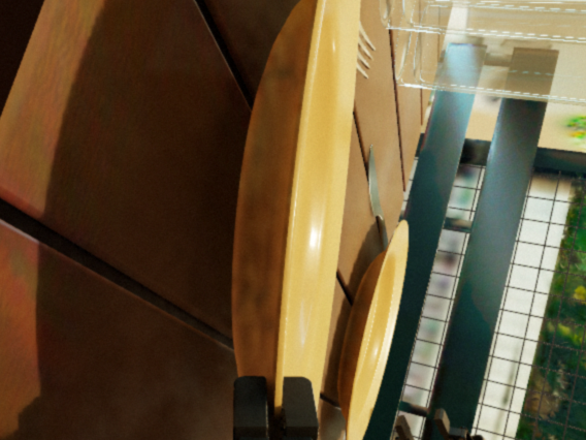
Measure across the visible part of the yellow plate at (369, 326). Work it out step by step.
True size ≈ 17.0 cm
Opposite edges: (345, 434), (392, 234)
Size in the image = √((392 − 345)² + (434 − 234)²) = 205 px
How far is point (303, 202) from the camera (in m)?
0.308
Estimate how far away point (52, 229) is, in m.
0.142
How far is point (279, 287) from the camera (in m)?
0.133
